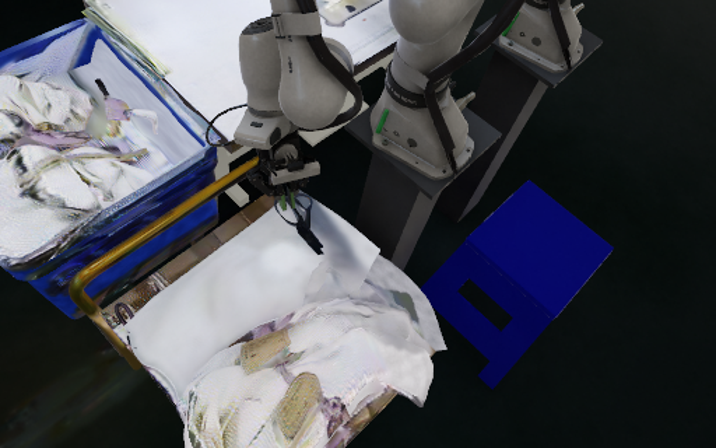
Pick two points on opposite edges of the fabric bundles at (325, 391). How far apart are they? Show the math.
Physical size: about 48.7 cm
Edges: (183, 434), (430, 360)
Size in the image = sqrt((430 - 183)^2 + (434 - 360)^2) = 258 px
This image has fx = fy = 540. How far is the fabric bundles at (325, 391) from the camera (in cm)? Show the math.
Depth = focal length * physical size / size in the image = 540 * 48.7 / 258 = 101.9 cm
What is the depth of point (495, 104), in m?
1.469
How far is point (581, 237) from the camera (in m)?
1.407
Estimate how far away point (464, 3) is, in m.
0.785
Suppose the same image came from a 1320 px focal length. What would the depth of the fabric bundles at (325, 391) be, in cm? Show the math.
Depth = focal length * physical size / size in the image = 1320 * 48.7 / 258 = 249.2 cm
